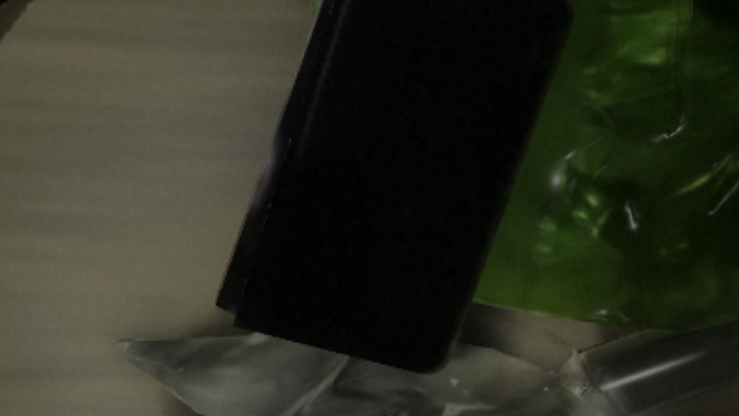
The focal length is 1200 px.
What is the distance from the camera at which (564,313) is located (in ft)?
1.635

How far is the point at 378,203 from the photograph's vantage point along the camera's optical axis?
43.1 centimetres

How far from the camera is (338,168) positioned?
424mm

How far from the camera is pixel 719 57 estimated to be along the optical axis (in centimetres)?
44.3

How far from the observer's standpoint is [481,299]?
0.493 m

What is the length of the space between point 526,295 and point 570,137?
7.3cm

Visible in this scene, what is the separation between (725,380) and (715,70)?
135mm

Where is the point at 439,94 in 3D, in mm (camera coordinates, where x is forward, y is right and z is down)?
(416, 24, -39)

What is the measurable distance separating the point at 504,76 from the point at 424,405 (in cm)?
16.1

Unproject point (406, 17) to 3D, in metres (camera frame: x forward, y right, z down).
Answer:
(0.404, 0.012, -0.064)

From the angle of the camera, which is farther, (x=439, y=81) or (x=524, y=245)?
(x=524, y=245)

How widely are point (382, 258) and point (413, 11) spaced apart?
3.63 inches

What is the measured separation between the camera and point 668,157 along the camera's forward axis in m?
0.449

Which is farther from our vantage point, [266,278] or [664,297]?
[664,297]

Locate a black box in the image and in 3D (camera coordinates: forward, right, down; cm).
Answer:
(375, 218), at (43.3, 0.2, 0.4)

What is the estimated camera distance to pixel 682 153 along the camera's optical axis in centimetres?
45.2

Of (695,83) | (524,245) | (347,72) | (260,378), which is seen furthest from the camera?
(260,378)

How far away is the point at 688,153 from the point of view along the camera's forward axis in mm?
454
